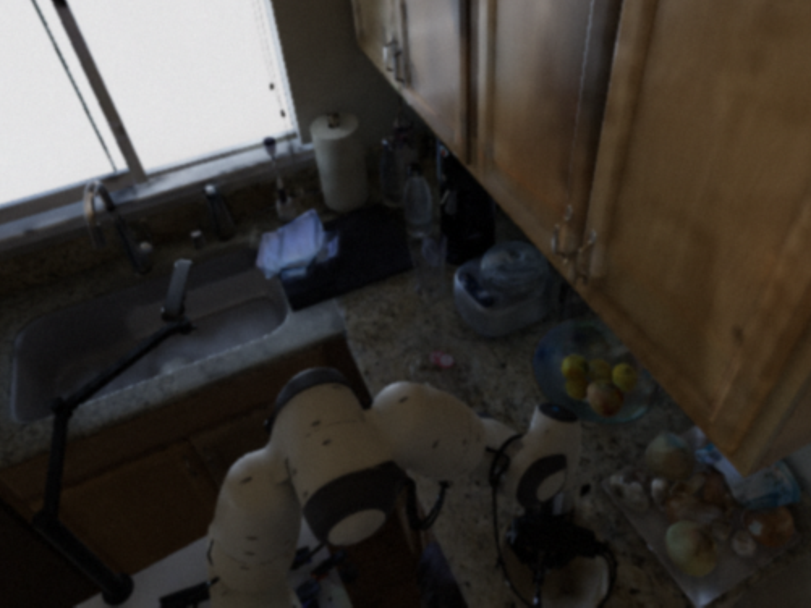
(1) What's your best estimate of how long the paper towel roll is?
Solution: 0.35 m
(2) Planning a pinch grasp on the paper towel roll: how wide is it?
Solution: 0.15 m
